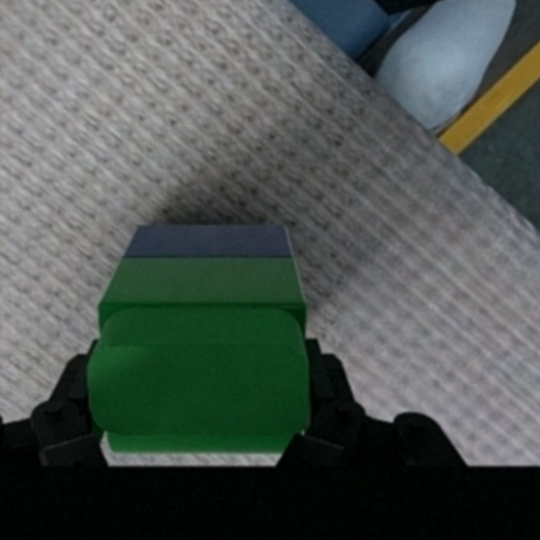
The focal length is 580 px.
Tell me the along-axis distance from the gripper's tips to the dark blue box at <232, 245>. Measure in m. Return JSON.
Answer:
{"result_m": 0.028}
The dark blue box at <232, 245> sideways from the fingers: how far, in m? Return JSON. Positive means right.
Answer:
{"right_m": 0.009}
